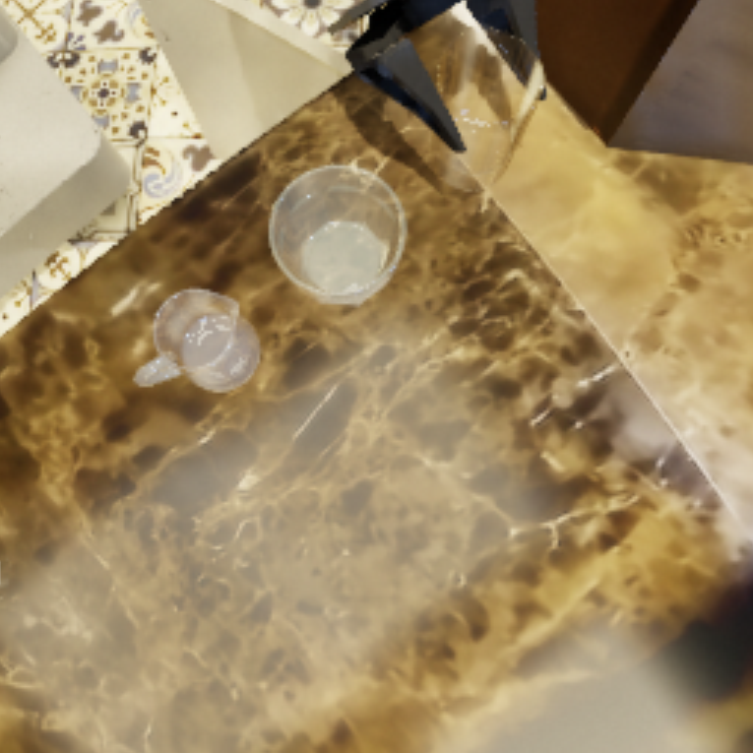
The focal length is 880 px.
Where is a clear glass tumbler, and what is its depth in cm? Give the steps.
Location: (311, 219)
Edges: (289, 183), (386, 280)
Apparent span = √((386 - 289)² + (280 - 183)²) = 137 px
True span ≈ 8.2 cm
Distance from the camera = focal length · true span / apparent span = 880 · 8.2 / 137 = 52.7 cm
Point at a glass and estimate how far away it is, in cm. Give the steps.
Location: (512, 81)
Edges: (446, 106), (531, 115)
Apparent span = √((531 - 446)² + (115 - 106)²) = 85 px
True span ≈ 4.6 cm
Distance from the camera = focal length · true span / apparent span = 880 · 4.6 / 85 = 47.6 cm
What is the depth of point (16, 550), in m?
0.572
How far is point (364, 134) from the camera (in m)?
0.586
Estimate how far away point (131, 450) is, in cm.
57.4
